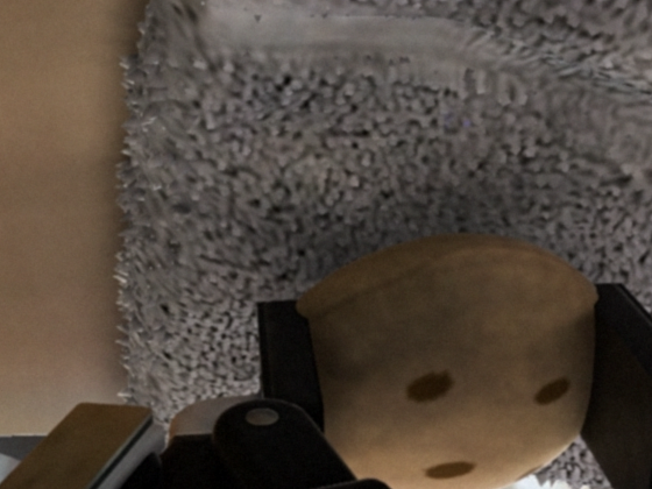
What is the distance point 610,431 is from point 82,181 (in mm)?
104

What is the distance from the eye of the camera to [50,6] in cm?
16.9

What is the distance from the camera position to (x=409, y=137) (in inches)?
6.80

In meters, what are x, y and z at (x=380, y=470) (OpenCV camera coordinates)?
(0.008, 0.034, 0.160)

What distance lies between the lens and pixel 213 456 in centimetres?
12.7

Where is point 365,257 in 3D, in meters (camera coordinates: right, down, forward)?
(0.006, 0.002, 0.160)

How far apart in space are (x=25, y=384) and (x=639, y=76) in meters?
0.160

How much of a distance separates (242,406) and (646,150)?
0.087m

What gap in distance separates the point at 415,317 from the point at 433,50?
0.129 feet

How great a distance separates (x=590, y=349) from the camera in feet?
0.524

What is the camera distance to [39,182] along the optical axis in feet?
0.654

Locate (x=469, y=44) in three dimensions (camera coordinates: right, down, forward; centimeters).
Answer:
(2.0, -2.8, 15.9)

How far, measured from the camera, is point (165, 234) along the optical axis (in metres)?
0.188

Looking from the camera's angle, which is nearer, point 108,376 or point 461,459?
point 461,459

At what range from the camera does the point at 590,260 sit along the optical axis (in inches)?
7.87

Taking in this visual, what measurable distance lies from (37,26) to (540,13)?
0.078 meters

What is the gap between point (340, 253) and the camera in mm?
191

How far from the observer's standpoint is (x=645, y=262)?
0.669 ft

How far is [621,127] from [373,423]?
0.063 m
